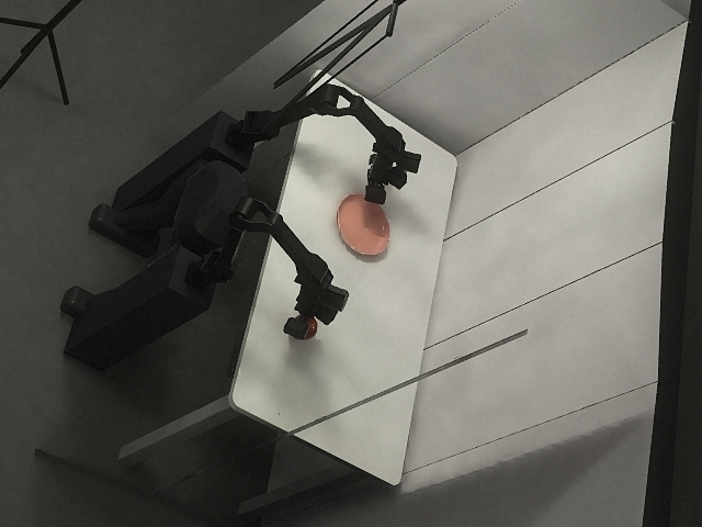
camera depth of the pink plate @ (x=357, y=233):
14 ft
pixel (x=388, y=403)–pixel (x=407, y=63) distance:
3 ft
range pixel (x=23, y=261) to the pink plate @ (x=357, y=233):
3 ft
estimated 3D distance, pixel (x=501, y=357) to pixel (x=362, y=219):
2 ft
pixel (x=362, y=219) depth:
15 ft
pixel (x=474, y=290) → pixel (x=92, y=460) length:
4 ft
